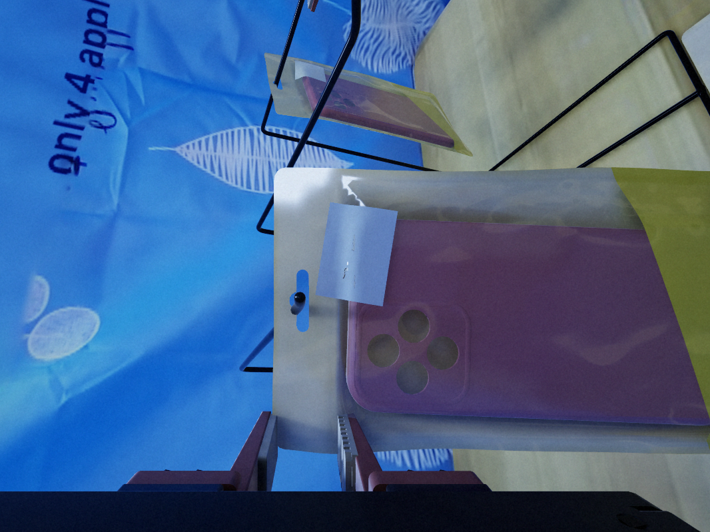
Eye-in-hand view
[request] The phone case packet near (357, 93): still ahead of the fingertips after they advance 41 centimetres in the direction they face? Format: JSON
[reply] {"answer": false}
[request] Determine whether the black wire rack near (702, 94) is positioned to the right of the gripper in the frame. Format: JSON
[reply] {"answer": true}
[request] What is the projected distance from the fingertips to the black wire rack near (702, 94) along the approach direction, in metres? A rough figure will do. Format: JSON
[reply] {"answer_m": 0.11}
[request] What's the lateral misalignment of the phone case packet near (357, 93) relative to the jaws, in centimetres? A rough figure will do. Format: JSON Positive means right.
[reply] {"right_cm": 5}
